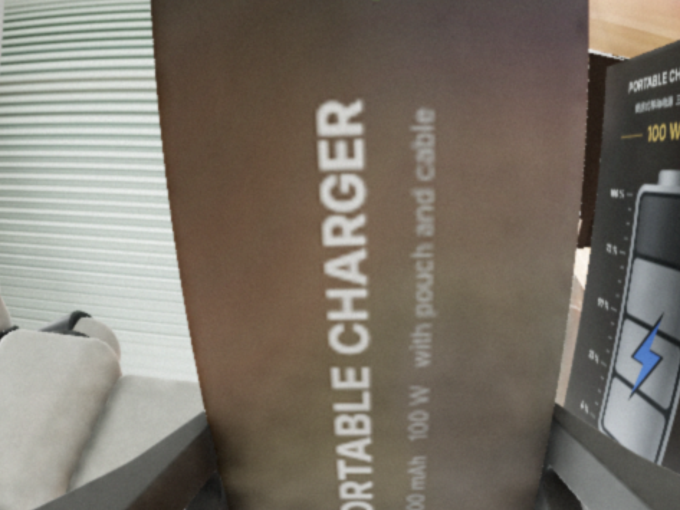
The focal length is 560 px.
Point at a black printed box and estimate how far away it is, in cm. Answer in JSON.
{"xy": [365, 464], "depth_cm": 9.7}
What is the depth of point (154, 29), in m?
0.069
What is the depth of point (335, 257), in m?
0.082
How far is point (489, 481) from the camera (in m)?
0.099
